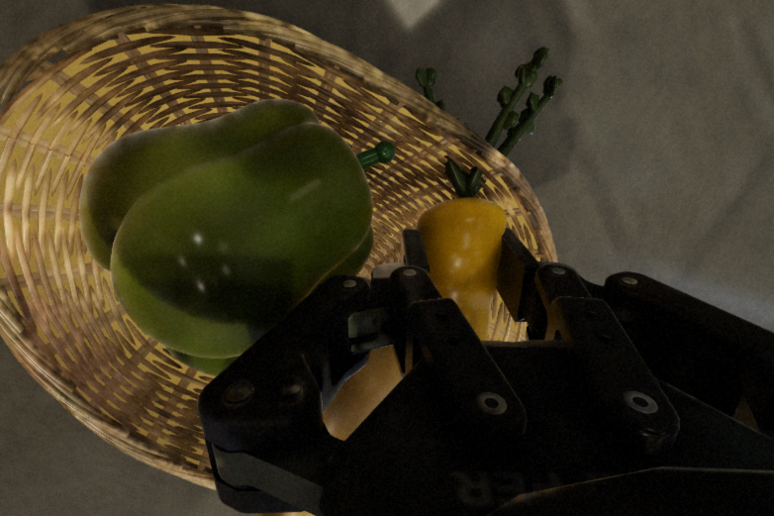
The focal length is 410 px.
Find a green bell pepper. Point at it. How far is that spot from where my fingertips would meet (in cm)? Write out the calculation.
Where the fingertips would meet: pixel (454, 249), depth: about 17.0 cm
Green bell pepper: pixel (197, 247), depth: about 10.0 cm
Forward = object depth - fingertip depth = 10.0 - 17.0 = -7.0 cm
Right of the fingertips: about -7.7 cm
Down from the fingertips: about -0.2 cm
Distance = sqrt(forward^2 + right^2 + down^2) = sqrt((-7.0)^2 + (-7.7)^2 + (-0.2)^2) = 10.4 cm
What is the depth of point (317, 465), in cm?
7.4
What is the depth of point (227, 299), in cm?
10.4
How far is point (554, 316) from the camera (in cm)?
10.3
